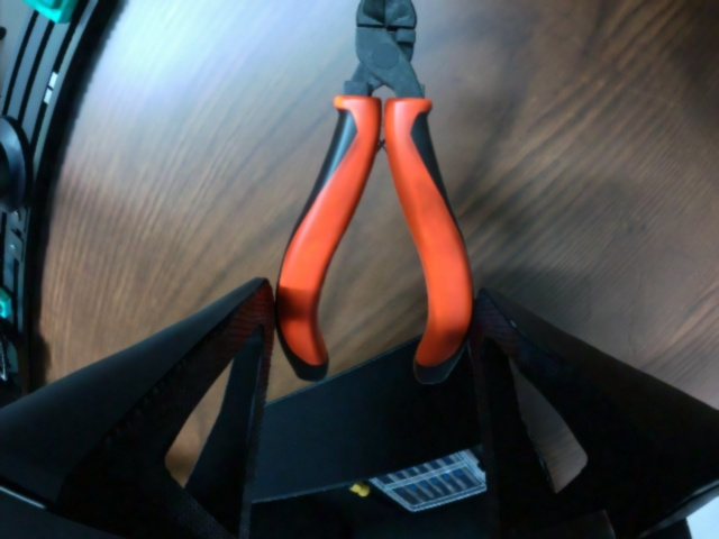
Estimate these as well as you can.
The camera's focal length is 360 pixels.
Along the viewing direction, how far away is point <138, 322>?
21.1 centimeters
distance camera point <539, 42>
12.4 centimeters
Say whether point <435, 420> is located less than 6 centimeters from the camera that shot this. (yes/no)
no
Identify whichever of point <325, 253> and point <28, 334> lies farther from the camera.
point <28, 334>
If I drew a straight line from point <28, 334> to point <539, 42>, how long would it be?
43.0 centimeters
